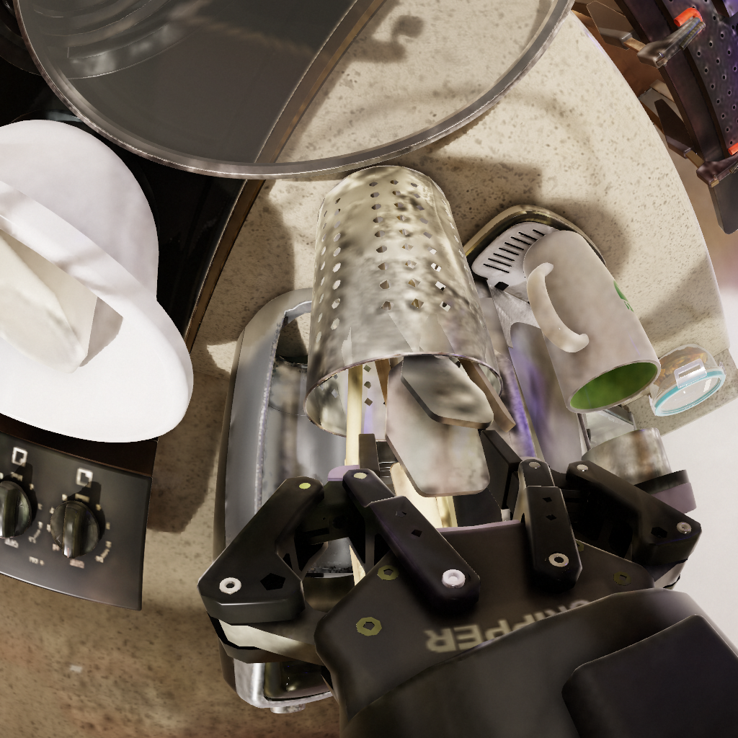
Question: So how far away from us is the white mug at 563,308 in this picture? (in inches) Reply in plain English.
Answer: The camera sees the white mug at 563,308 at a depth of 10 in.

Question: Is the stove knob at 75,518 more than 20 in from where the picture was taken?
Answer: no

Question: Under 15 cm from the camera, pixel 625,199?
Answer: no

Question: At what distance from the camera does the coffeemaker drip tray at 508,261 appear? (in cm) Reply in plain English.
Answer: The range from the camera to the coffeemaker drip tray at 508,261 is 32 cm.

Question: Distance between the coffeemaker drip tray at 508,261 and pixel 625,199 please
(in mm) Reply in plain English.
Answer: The actual distance between the coffeemaker drip tray at 508,261 and pixel 625,199 is close to 145 mm.

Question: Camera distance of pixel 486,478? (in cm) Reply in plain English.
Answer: The estimated depth of pixel 486,478 from the camera is 13 cm.

